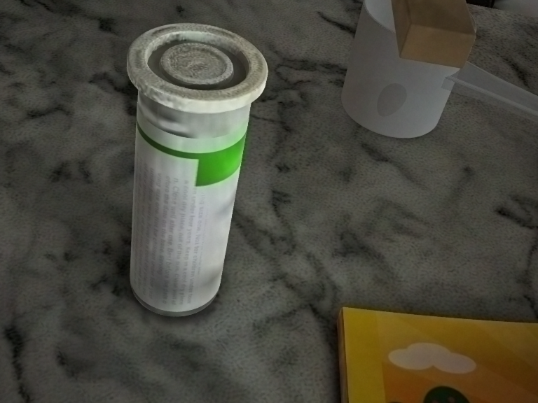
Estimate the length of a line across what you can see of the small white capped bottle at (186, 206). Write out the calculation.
True size ≈ 2.8 cm
Edges: (133, 200), (232, 212)
Apparent size = √((232 − 133)² + (212 − 200)²) = 100 px
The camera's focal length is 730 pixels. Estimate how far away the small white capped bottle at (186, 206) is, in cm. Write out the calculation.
Distance = focal length × true size / apparent size = 730 × 2.8 / 100 = 20.4 cm
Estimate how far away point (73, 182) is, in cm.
26.2
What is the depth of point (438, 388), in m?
0.21
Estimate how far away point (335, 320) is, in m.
0.23
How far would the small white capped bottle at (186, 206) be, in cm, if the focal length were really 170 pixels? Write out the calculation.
Distance = focal length × true size / apparent size = 170 × 2.8 / 100 = 4.8 cm
